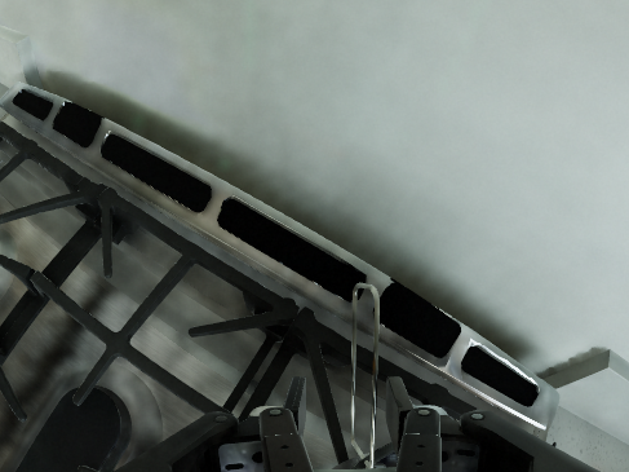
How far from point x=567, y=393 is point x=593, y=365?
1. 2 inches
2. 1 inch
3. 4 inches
1

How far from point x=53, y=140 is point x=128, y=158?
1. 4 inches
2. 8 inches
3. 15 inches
1

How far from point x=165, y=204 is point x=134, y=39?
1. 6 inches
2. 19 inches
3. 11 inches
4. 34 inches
1

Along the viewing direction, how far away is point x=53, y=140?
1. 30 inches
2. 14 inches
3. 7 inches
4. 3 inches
2

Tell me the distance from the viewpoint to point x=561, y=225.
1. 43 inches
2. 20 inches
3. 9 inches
3

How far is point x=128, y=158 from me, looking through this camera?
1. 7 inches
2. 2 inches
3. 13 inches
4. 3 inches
3

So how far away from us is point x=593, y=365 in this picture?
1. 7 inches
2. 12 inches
2

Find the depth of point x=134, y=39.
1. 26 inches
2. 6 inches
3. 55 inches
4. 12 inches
4

